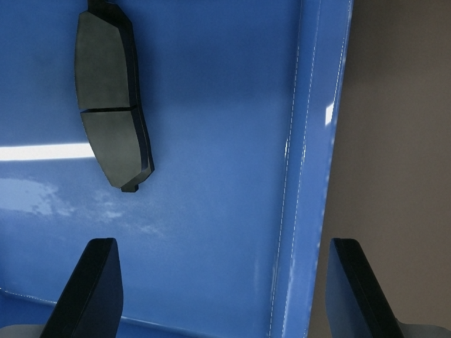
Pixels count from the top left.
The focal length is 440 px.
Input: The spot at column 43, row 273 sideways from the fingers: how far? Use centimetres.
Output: 13.6 centimeters to the left.
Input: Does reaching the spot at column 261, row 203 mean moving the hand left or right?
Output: Right.
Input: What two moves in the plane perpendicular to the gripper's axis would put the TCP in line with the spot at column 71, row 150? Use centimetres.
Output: 9.9 centimeters to the left, 3.1 centimeters down.
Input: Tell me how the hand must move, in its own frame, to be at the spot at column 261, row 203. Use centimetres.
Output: 2.2 centimeters to the right, 5.4 centimeters down, 13.8 centimeters forward.
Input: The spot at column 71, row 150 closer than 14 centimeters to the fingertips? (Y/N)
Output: N.
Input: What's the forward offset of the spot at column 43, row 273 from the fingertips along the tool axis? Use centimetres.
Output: 17.6 centimeters.
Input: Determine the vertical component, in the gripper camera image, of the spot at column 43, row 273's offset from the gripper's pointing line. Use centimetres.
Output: 13.2 centimeters down.
